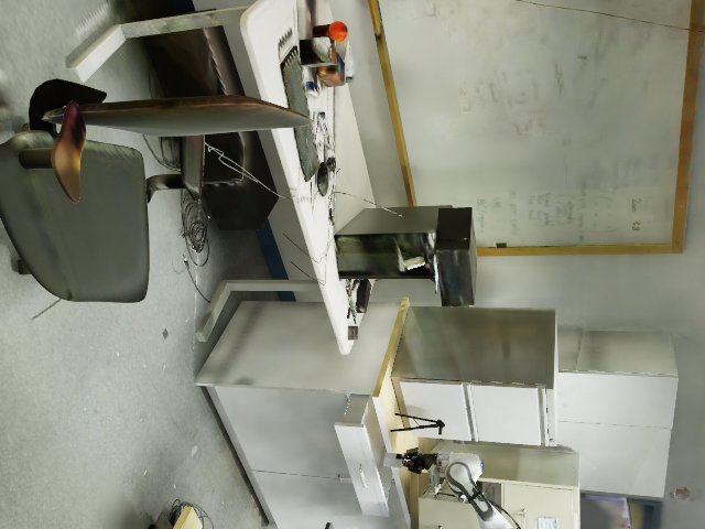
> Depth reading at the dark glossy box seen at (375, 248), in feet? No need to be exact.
9 ft
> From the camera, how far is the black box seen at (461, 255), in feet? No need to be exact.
9 ft
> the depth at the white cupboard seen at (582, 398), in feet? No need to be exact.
11 ft
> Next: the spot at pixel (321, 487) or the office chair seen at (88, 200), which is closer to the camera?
the office chair seen at (88, 200)
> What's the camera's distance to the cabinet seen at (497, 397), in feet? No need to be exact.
9 ft
